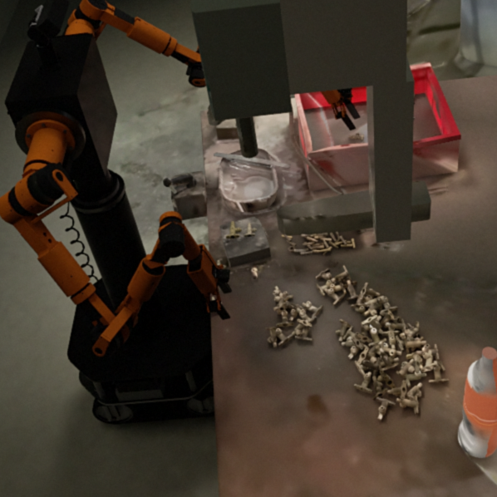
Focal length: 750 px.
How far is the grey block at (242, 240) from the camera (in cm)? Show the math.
Real size ≈ 12.6 cm
Opposite edges: (224, 246), (265, 235)
Size in pixels = √((265 − 224)² + (246 − 235)²) = 42 px
Depth = focal length × real size / size in pixels = 750 × 12.6 / 42 = 225.0 cm
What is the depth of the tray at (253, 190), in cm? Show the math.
Real size ≈ 19.3 cm
Opposite edges: (218, 181), (277, 192)
Size in pixels = √((277 − 218)² + (192 − 181)²) = 60 px
Depth = focal length × real size / size in pixels = 750 × 19.3 / 60 = 241.2 cm
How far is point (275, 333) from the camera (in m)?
1.959
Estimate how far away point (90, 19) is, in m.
2.188
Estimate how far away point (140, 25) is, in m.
2.215
